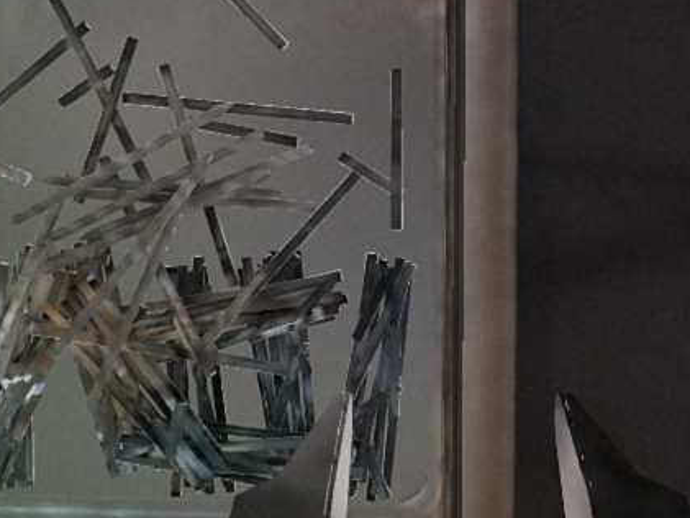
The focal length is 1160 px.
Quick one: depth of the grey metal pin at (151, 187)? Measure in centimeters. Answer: 28.8 cm
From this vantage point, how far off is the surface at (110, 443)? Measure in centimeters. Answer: 30.0 cm
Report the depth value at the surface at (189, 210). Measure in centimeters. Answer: 28.8 cm
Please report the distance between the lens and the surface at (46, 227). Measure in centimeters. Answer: 29.4 cm
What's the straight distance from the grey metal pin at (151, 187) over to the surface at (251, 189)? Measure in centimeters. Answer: 2.4 cm
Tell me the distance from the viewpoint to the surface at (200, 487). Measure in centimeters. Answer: 28.9 cm
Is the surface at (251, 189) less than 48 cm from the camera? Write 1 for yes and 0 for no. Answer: 1
